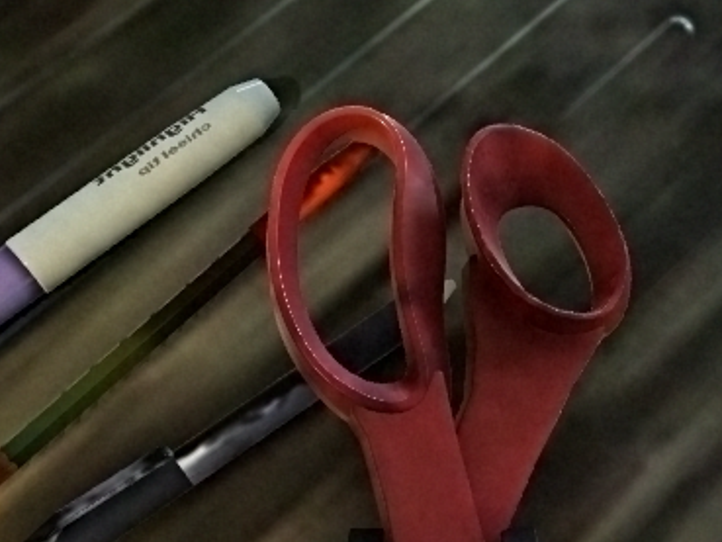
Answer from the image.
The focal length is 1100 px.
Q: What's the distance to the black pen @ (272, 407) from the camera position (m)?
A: around 0.279 meters
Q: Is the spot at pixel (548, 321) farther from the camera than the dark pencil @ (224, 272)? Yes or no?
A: no
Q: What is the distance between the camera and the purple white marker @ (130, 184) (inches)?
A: around 11.8 inches
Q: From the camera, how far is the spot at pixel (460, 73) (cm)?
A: around 33.1 centimeters
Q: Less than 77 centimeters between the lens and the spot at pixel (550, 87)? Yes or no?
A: yes
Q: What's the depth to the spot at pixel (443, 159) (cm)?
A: around 31.9 centimeters
